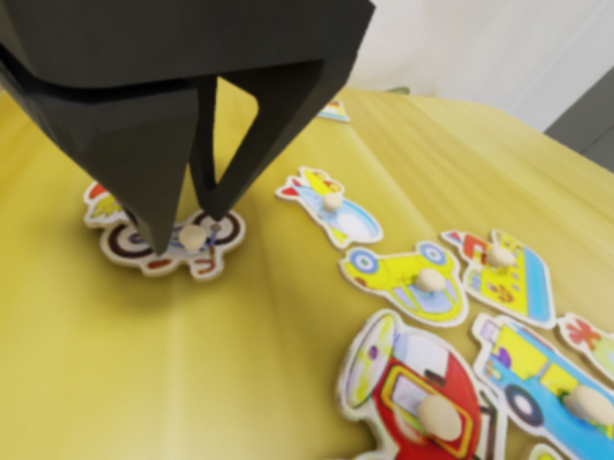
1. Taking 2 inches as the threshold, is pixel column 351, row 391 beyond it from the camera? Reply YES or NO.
YES
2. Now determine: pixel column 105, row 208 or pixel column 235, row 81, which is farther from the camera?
pixel column 105, row 208
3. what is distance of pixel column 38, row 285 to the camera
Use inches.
approx. 3.2 inches
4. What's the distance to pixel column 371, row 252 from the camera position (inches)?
approx. 5.8 inches
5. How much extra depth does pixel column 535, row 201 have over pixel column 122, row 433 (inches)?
approx. 7.5 inches
